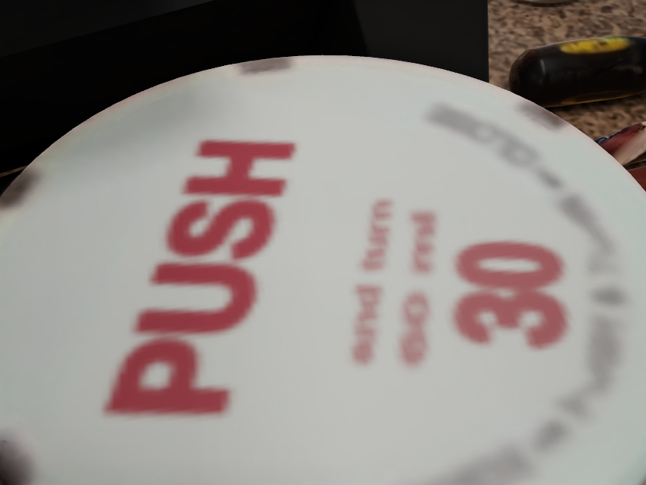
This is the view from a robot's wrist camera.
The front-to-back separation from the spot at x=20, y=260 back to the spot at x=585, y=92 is 0.337 m.
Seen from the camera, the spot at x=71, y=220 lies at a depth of 0.072 m.
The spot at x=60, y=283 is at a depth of 0.067 m.
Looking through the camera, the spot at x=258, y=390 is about 0.060 m away.
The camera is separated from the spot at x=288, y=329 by 0.064 m.
